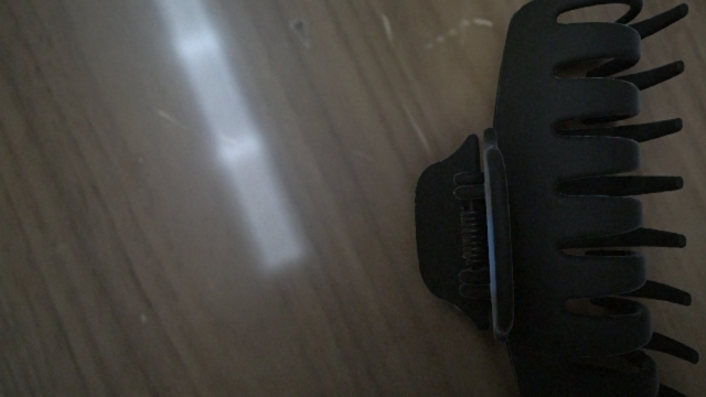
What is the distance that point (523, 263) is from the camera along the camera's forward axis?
9.9cm

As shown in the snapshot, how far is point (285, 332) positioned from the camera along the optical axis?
12.6 centimetres

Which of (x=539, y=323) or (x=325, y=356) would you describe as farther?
(x=325, y=356)

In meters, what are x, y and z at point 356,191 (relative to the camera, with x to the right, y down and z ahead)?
(0.001, -0.002, 0.126)

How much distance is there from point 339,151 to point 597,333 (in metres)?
0.074

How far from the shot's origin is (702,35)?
12.7cm

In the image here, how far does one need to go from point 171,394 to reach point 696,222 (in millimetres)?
151

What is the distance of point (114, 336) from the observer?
12.6 centimetres

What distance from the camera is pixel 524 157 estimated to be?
0.324 ft

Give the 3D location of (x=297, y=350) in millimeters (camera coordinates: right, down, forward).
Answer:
(-15, 41, 126)

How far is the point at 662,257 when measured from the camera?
126mm

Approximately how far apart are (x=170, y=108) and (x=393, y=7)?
67 mm

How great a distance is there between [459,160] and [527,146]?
17mm

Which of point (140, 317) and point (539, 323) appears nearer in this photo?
point (539, 323)

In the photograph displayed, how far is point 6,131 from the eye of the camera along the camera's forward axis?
0.126m

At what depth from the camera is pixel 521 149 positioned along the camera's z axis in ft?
0.326

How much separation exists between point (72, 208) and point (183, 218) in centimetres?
3.0

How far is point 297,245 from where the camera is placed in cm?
12.6

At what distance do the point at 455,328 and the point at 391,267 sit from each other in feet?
0.079

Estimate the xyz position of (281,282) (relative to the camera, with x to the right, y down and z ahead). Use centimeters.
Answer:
(-1.9, 2.3, 12.6)

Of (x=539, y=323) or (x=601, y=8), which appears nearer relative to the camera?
(x=539, y=323)
